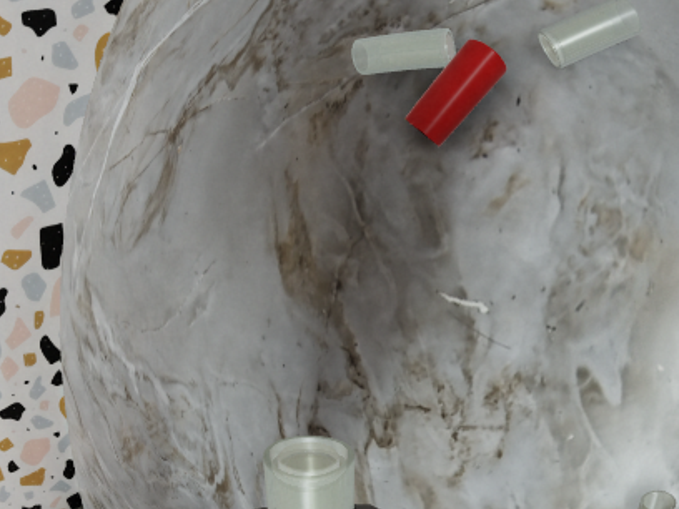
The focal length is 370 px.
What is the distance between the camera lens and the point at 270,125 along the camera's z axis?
16.6 cm

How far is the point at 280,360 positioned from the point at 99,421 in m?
0.29

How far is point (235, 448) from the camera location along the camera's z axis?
18.5 centimetres

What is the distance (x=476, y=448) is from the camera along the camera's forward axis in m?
0.12

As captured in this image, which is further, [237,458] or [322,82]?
[237,458]

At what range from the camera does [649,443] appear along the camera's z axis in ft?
0.28

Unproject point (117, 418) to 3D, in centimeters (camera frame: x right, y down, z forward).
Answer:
(-20.5, 14.7, 27.1)

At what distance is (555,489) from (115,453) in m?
0.38

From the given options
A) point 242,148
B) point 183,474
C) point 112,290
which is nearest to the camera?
point 242,148

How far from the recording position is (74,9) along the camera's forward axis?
269 millimetres

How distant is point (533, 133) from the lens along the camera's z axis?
0.11 metres

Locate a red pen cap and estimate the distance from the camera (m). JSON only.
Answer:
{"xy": [463, 97], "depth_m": 0.107}

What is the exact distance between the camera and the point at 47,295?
36.5cm

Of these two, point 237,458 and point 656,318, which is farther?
point 237,458

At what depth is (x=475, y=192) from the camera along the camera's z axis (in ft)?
0.39

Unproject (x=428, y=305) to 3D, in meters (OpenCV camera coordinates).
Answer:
(0.032, 0.018, 0.129)

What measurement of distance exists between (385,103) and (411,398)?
11.5 centimetres

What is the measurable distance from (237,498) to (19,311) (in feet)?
1.24
